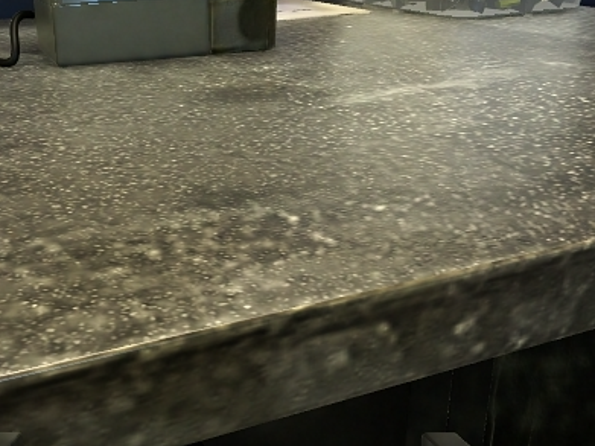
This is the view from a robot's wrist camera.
the camera and the beige paper sheet at (306,6) more than 200 centimeters apart? Yes or no? no
the camera and the surface at (227,136) more than 20 centimeters apart? Yes or no? yes
the camera and the surface at (128,293) more than 20 centimeters apart? Yes or no? yes
